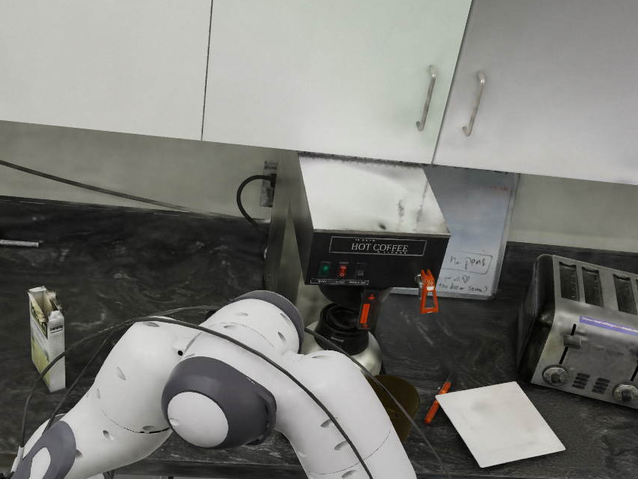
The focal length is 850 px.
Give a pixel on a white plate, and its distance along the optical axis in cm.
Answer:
(494, 438), 156.5 cm

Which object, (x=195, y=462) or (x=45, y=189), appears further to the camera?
(x=45, y=189)

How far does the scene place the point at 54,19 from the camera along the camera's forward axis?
1287 mm

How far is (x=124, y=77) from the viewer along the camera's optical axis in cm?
134.6

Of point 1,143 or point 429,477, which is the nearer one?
point 429,477

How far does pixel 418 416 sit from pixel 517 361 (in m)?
0.300

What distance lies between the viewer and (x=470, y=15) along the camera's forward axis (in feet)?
4.327

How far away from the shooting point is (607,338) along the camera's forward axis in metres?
1.610

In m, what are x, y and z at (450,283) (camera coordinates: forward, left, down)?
(1.909, -0.298, 0.099)

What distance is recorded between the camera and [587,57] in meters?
1.370

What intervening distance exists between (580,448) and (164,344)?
3.174 feet

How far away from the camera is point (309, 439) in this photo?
0.890 m

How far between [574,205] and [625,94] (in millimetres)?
540

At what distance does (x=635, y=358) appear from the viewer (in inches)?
63.71

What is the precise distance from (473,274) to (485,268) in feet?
0.097

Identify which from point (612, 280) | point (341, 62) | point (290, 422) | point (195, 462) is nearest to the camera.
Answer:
point (290, 422)

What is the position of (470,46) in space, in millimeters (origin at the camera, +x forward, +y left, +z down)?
(1348, -242, -309)

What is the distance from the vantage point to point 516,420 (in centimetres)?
161.2
